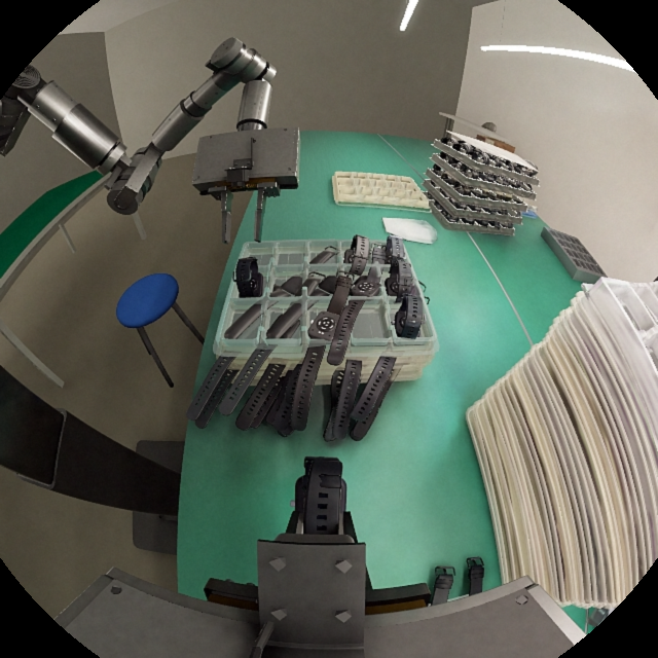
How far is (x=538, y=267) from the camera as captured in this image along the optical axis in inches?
25.20

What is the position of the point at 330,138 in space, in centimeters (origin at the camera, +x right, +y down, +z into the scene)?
(0.9, -113.6, 137.4)

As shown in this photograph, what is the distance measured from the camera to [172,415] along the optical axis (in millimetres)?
1077

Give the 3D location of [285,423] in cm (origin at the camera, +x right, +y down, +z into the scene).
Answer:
(-5.6, 12.1, 33.8)

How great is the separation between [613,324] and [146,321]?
118.1 cm

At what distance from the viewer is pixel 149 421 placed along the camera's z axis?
3.434ft

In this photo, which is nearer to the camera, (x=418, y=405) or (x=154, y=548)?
(x=418, y=405)

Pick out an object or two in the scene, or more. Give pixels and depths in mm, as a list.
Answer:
- small dark grey tray (571,253): 656 mm

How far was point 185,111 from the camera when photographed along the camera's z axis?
0.335 metres

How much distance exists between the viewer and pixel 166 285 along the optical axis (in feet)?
3.285

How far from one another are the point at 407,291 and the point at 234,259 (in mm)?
400

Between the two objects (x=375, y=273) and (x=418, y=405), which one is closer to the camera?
(x=418, y=405)

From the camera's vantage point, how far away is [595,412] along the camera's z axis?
0.492 ft

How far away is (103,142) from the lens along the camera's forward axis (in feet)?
0.976

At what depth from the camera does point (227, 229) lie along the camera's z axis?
13.59 inches

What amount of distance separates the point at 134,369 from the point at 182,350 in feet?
1.007

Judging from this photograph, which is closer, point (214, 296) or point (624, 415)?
point (624, 415)

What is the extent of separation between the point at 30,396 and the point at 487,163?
1.098m
